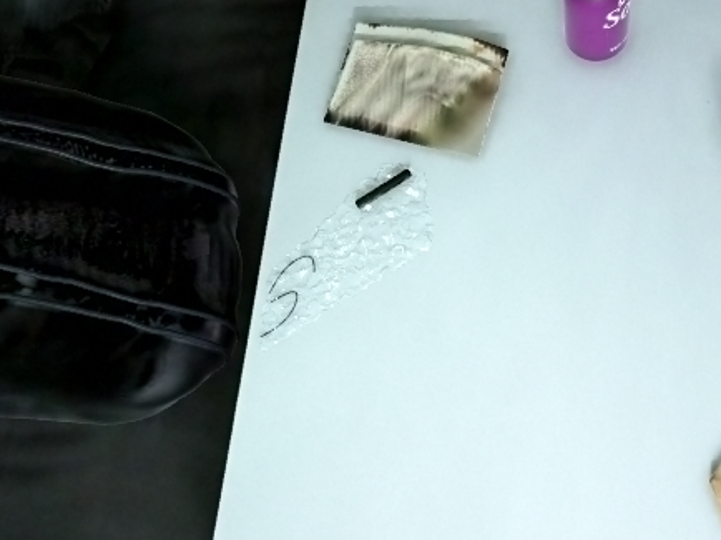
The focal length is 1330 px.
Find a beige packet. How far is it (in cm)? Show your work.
Pixel: (391, 72)
Edge pixels: (342, 66), (494, 102)
Size in the image = √((494 - 342)² + (102 - 66)²) = 156 px
True size ≈ 16.4 cm
Depth = focal length × true size / size in the image = 1330 × 16.4 / 156 = 139.8 cm
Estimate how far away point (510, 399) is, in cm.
122.9
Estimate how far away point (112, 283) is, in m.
1.319
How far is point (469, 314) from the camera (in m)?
1.266
